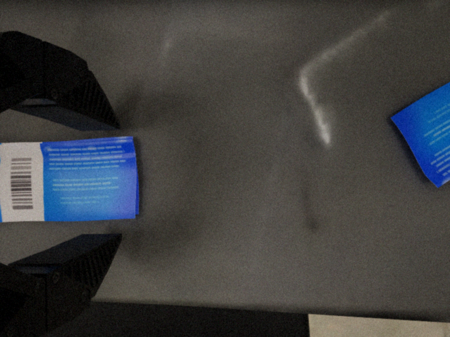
**Question:** Identify whether the spot at <411, 130> is left or right of the gripper in the image.
**Answer:** The side of the gripper that the spot at <411, 130> is on is the right.

**Question:** Find the left/right offset of the spot at <123, 203> relative to the tips of the gripper.
**Answer:** In the left-right direction, the spot at <123, 203> is displaced from the claw by 1.0 centimeters right.

**Question:** What's the approach-axis offset to the spot at <123, 203> from the fingertips?
**Answer:** The remaining forward travel before the fingers are even with the spot at <123, 203> is 0.6 centimeters.

**Question:** In the wrist cam view, is the spot at <411, 130> up or down from where the gripper points, and by how much?
**Answer:** In the wrist camera image, the vertical offset of the spot at <411, 130> from the gripper's pointing line is 3.6 centimeters up.

